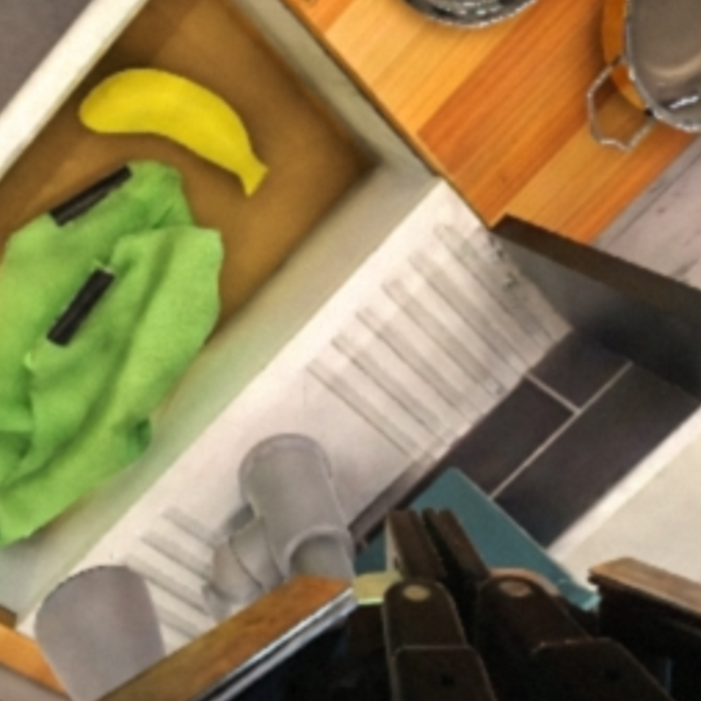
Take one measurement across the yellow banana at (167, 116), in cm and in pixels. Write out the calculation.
Real span ≈ 8.3 cm
Opposite edges: (96, 86), (250, 151)
Apparent span = sqrt((250 - 96)^2 + (151 - 86)^2) = 167 px
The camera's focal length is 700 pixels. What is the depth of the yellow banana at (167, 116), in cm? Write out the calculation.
Depth = focal length * real span / apparent span = 700 * 8.3 / 167 = 34.8 cm
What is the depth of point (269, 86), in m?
0.379
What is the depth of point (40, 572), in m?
0.416
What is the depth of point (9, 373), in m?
0.406
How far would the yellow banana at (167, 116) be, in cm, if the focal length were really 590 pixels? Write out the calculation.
Depth = focal length * real span / apparent span = 590 * 8.3 / 167 = 29.3 cm
